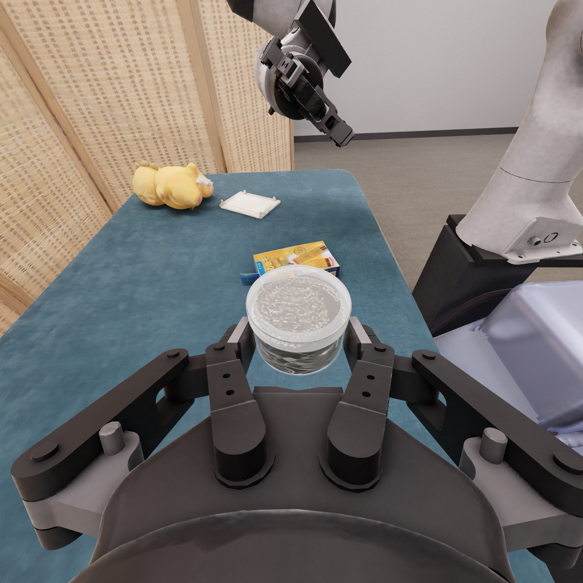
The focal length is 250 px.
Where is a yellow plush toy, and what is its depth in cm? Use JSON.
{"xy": [158, 184], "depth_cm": 62.6}
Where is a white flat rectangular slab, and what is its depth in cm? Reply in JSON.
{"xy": [242, 204], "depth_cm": 68.9}
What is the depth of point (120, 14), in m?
0.68
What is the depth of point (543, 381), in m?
0.39
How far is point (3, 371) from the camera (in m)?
0.37
